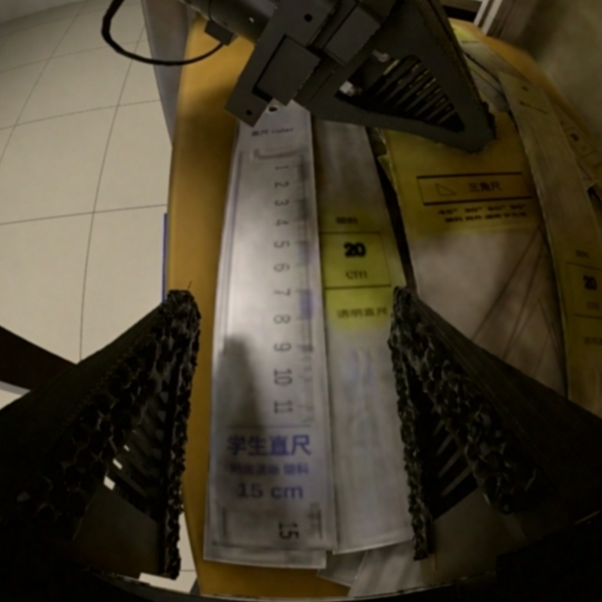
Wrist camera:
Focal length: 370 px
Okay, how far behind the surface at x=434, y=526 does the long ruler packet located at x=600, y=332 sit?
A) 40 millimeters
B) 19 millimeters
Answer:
A)
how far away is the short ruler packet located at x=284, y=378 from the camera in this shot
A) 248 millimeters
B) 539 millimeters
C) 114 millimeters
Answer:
C)
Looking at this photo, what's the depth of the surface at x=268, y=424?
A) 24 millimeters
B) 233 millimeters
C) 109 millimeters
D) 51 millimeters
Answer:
C)
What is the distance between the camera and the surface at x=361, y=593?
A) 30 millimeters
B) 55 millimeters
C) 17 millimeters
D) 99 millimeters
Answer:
D)
